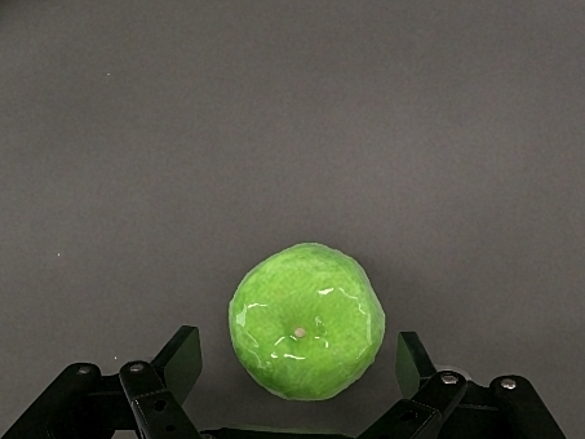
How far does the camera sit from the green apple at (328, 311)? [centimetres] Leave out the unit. 13.6
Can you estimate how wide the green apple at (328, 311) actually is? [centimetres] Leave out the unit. 6.5
